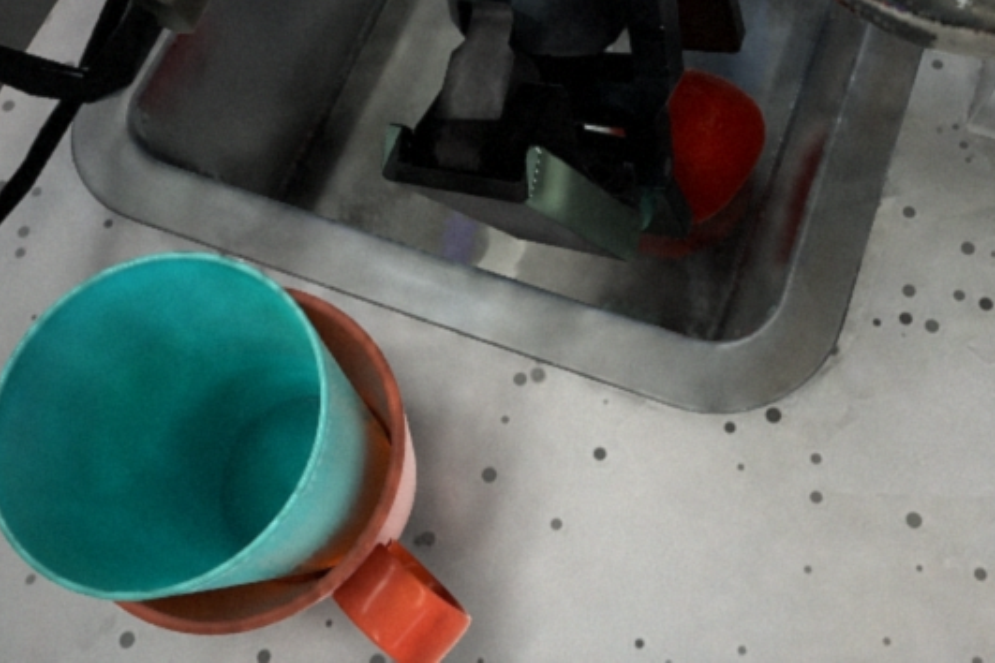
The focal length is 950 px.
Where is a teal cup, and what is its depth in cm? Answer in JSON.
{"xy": [162, 439], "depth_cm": 17.1}
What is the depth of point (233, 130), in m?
0.264
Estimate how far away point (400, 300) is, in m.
0.207
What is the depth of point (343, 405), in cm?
14.1
